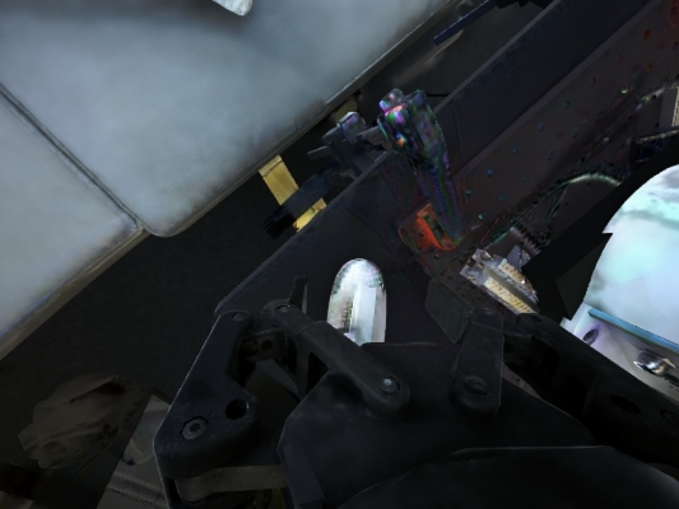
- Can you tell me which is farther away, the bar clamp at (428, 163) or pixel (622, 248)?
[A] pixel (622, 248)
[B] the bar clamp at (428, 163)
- [A]
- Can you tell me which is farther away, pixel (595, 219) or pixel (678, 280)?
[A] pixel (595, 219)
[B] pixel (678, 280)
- [A]
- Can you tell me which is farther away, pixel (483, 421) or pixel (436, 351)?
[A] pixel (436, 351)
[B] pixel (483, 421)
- [A]
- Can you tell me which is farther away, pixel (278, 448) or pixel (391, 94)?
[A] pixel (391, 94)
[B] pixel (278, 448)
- [A]
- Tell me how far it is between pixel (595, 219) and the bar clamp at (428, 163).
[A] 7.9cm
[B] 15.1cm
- [B]
